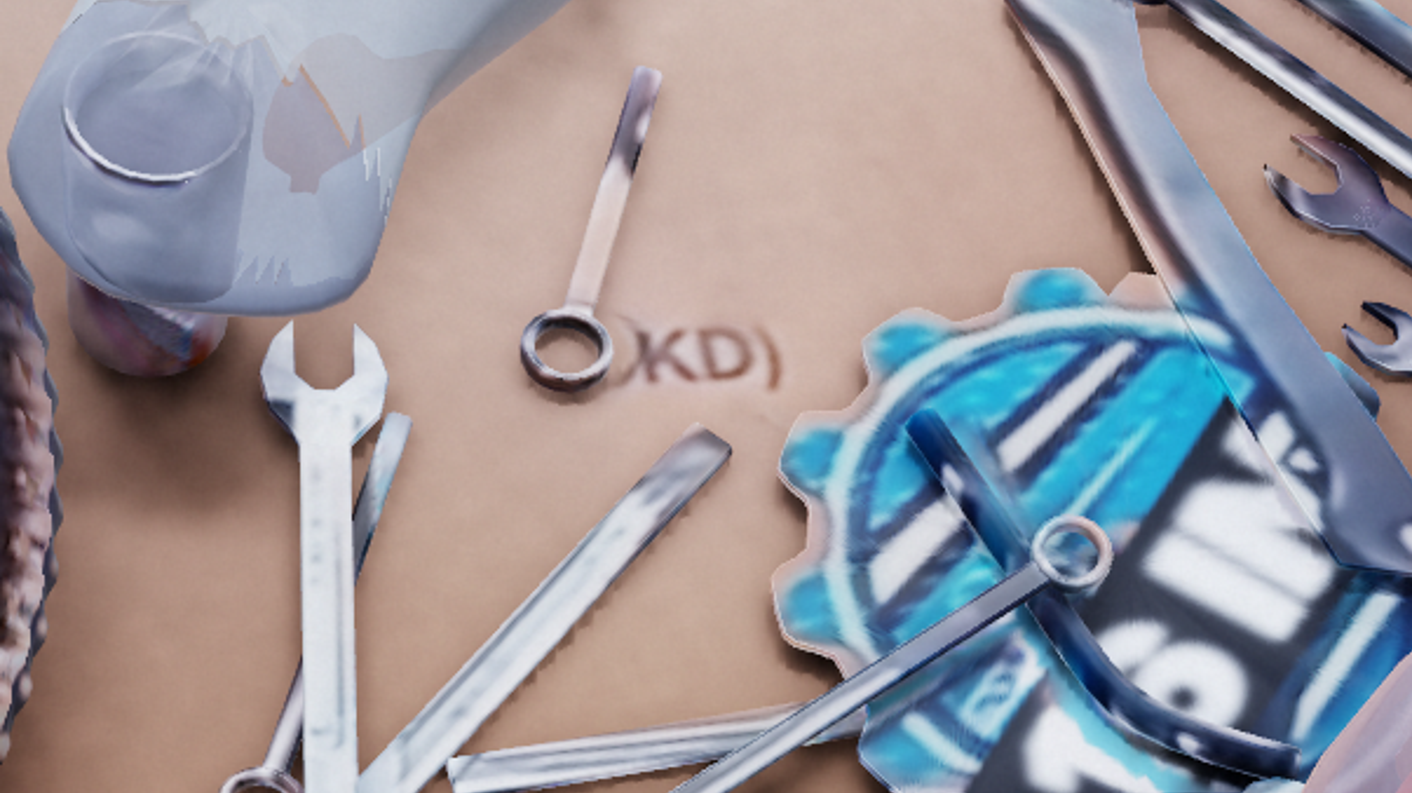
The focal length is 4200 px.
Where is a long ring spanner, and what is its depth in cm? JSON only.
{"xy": [883, 681], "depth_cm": 120.0}
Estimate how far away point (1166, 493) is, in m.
1.263
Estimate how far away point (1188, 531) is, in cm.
125.8
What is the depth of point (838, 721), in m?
1.196
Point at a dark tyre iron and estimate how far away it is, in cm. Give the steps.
Location: (1103, 672)
Edges: (1037, 622), (1273, 776)
Apparent span = √((1273 − 1037)² + (776 − 622)²) = 282 px
Real span ≈ 8.2 cm
Depth = focal length × real span / apparent span = 4200 × 8.2 / 282 = 122.1 cm
